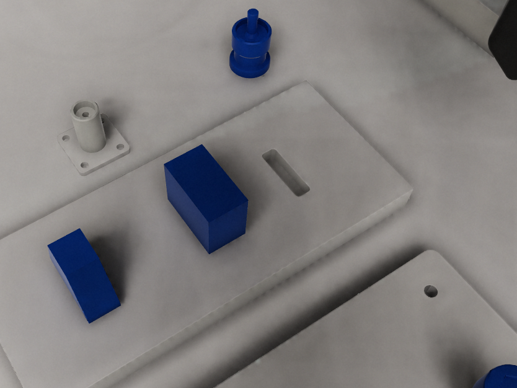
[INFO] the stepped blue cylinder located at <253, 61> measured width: 1.2 cm.
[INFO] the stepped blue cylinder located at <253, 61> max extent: 2.3 cm.
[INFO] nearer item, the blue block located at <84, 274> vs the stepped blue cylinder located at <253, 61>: The blue block.
